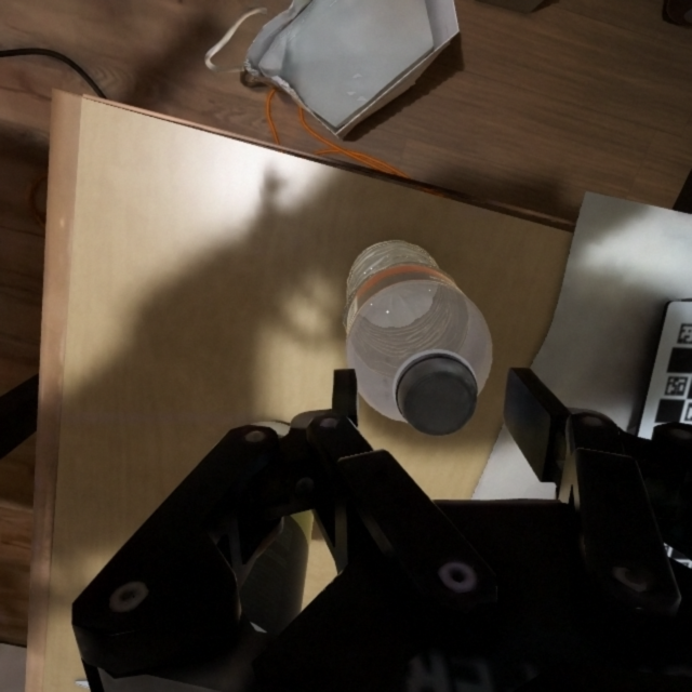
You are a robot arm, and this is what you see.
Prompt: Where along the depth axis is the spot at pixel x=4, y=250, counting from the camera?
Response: 111.2 centimeters

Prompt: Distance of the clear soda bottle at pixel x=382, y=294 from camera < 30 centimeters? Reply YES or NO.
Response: YES

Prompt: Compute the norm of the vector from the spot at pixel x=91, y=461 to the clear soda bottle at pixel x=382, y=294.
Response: 34.0 centimeters

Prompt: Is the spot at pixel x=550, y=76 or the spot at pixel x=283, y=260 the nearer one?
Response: the spot at pixel x=283, y=260

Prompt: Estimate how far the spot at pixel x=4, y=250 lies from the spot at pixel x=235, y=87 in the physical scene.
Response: 67.0 centimeters

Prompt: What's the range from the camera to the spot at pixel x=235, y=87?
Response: 98.8 centimeters

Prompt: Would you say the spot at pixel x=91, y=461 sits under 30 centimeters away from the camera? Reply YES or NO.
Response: NO

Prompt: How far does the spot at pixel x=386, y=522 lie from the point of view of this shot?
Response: 7.9 centimeters

